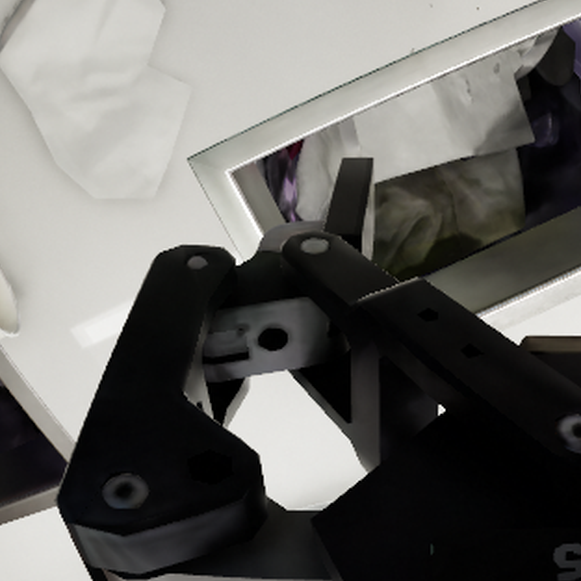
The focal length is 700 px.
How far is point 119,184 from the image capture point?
38.3 cm

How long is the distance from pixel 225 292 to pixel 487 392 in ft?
0.157

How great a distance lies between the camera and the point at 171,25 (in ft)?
1.157

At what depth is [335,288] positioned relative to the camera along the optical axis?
10.5 cm

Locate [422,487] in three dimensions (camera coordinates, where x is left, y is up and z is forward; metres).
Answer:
(-0.014, -0.023, 0.078)

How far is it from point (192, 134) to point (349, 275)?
0.962 feet

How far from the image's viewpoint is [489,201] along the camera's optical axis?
23.69 inches

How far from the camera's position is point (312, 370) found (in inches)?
4.90

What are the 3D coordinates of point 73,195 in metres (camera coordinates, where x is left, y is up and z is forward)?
(0.129, 0.052, 0.400)

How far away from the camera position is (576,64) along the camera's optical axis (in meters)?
0.663

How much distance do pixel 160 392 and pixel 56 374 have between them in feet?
1.313

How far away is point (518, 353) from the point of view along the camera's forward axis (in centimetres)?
8.3

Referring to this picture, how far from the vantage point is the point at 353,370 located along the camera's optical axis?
104 mm
